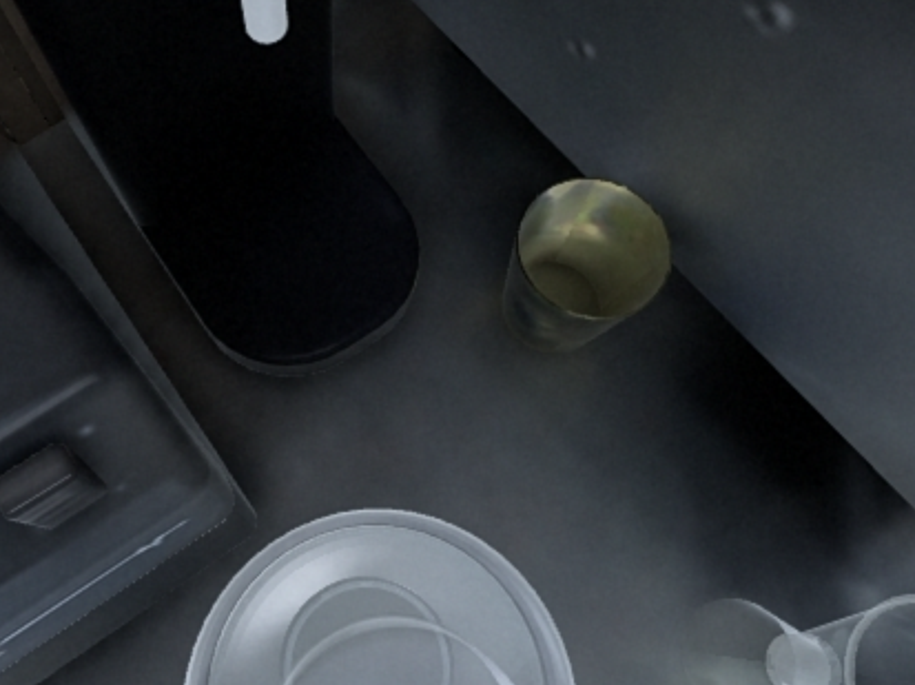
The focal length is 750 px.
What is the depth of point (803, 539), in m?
0.309
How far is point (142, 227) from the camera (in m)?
0.320
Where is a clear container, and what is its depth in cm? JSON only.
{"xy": [426, 650], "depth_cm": 11.2}
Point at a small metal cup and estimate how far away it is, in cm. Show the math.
Pixel: (592, 225)
Edge pixels: (502, 304), (655, 210)
Apparent size = sqrt((655 - 502)^2 + (304 - 210)^2) = 180 px
Actual size ≈ 6.8 cm
Depth = focal length * actual size / apparent size = 750 * 6.8 / 180 = 28.3 cm
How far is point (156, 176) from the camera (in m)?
0.288
